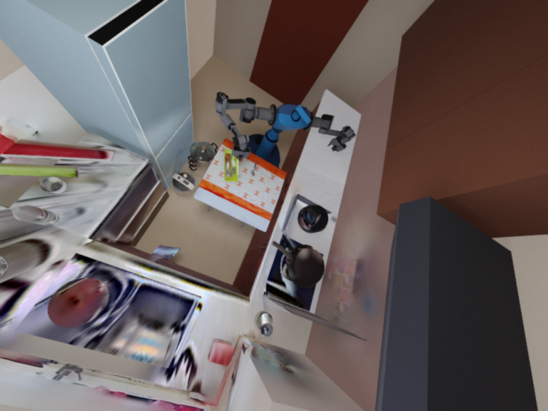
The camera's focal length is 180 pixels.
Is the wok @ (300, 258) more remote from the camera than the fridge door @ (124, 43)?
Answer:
yes
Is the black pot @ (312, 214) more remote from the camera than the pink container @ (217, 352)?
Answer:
yes
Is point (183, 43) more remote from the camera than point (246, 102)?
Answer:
no
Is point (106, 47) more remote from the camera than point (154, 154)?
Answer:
no
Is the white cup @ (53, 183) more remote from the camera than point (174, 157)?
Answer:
no
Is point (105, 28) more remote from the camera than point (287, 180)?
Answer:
no
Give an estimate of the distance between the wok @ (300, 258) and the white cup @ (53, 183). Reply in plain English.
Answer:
The Euclidean distance from the wok @ (300, 258) to the white cup @ (53, 183) measures 1.63 meters.
